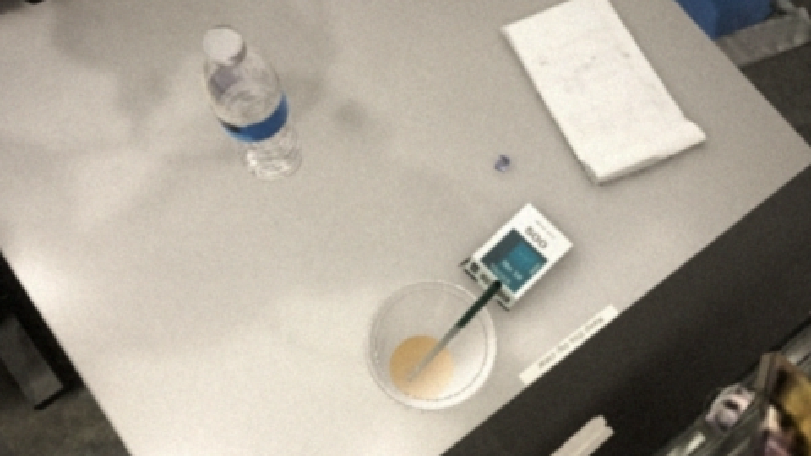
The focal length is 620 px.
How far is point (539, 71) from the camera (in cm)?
68.9
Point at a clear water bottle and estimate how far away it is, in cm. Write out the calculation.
Position in the image: (262, 151)
Edge pixels: (221, 126), (287, 100)
Size in the image = √((287 − 221)² + (126 − 100)²) = 71 px
True size ≈ 6.0 cm
Distance from the camera = focal length × true size ÷ size in the image = 620 × 6.0 ÷ 71 = 52.4 cm
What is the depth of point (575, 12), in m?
0.710
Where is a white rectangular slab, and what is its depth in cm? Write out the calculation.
Position in the image: (595, 98)
Edge pixels: (555, 5), (651, 165)
Size in the image = √((651 − 555)² + (165 − 5)²) = 187 px
True size ≈ 21.7 cm
Distance from the camera = focal length × true size ÷ size in the image = 620 × 21.7 ÷ 187 = 71.9 cm
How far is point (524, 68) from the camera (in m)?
0.695
